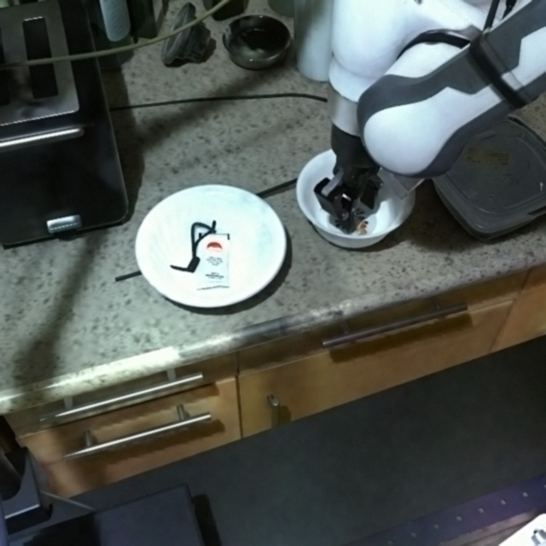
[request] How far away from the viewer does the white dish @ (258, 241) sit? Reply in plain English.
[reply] Measured from the camera, the white dish @ (258, 241) is 101.7 centimeters away.
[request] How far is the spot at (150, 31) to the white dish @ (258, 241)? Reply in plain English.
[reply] Taking depth into account, the spot at (150, 31) and the white dish @ (258, 241) are 42.4 centimeters apart.
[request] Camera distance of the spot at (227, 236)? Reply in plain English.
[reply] From the viewpoint of this photo, the spot at (227, 236) is 102.6 centimeters away.
